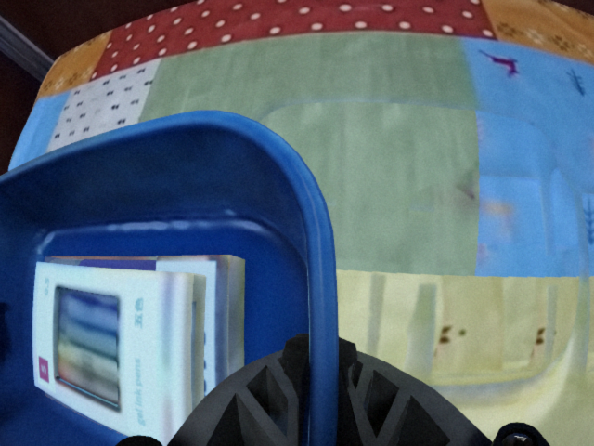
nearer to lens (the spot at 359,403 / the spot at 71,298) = spot at 359,403
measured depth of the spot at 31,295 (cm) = 16.7
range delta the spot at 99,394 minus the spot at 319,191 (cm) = 3.7
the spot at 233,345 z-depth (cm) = 11.5
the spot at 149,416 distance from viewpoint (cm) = 9.9
